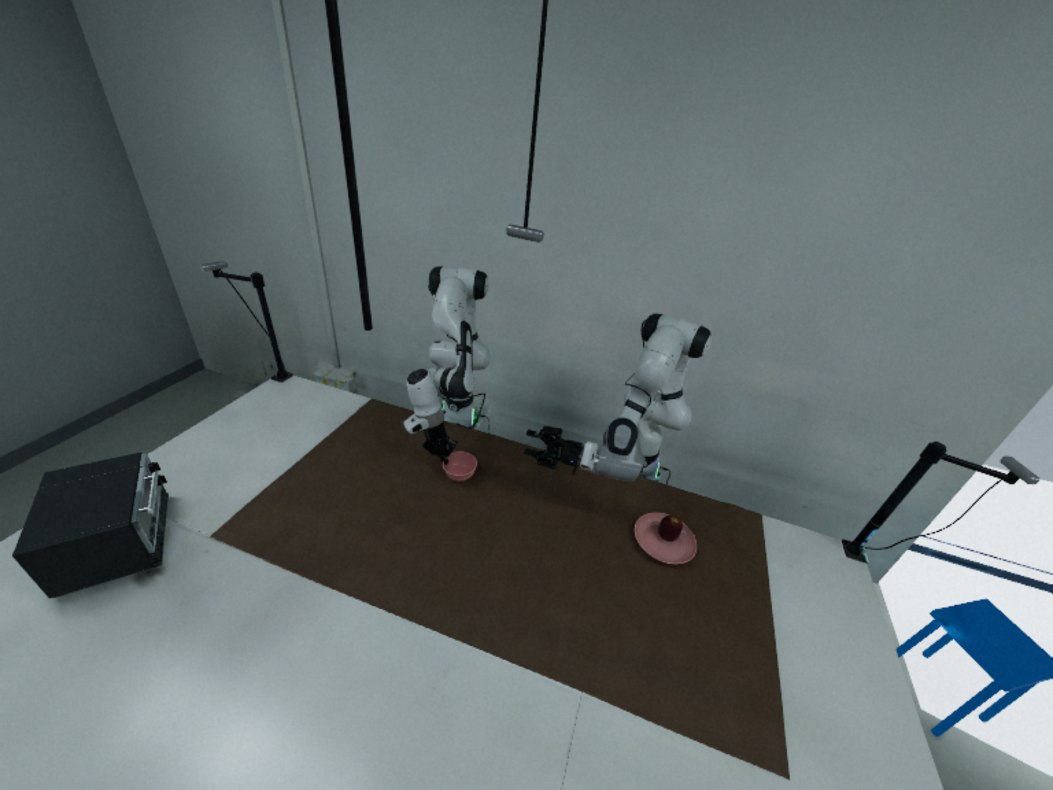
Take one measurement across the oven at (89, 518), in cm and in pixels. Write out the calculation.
Physical size: about 33.8 cm
Edge pixels: (78, 464), (103, 582)
Size in pixels = sqrt((103 - 78)^2 + (582 - 464)^2) = 121 px
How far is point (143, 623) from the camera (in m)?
1.120
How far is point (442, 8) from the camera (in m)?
1.673
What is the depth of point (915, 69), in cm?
134.7
